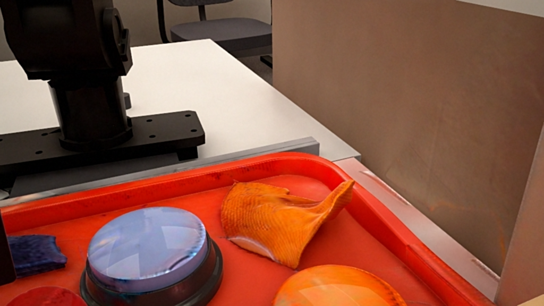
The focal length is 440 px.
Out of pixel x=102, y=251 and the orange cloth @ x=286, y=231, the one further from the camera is the orange cloth @ x=286, y=231.
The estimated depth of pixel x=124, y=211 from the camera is 35.1 cm.
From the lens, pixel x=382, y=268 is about 29.0 cm away.
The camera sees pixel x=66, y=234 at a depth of 32.6 cm.
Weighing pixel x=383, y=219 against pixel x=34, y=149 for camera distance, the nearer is pixel x=383, y=219.
